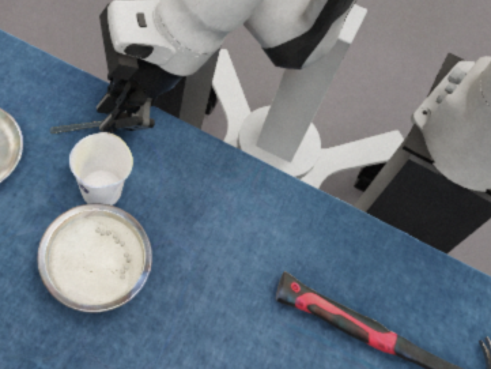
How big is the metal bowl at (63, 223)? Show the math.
Physical size ≈ 13.6 cm
Edge pixels: (54, 297), (134, 218)
Apparent size = √((134 − 54)² + (297 − 218)²) = 112 px
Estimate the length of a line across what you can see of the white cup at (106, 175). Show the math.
Physical size ≈ 9.4 cm
Edge pixels: (89, 134), (117, 199)
Apparent size = √((117 − 89)² + (199 − 134)²) = 71 px
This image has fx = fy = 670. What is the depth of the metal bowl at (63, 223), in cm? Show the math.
Distance from the camera = focal length × physical size ÷ apparent size = 670 × 13.6 ÷ 112 = 81.4 cm
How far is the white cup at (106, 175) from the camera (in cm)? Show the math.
Distance from the camera = focal length × physical size ÷ apparent size = 670 × 9.4 ÷ 71 = 88.7 cm
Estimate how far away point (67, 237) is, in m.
0.838
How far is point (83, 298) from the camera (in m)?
0.799
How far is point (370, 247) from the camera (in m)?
0.887
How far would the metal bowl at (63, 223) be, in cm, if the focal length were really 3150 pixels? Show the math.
Distance from the camera = focal length × physical size ÷ apparent size = 3150 × 13.6 ÷ 112 = 382.5 cm
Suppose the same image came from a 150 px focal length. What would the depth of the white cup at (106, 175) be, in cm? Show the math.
Distance from the camera = focal length × physical size ÷ apparent size = 150 × 9.4 ÷ 71 = 19.9 cm
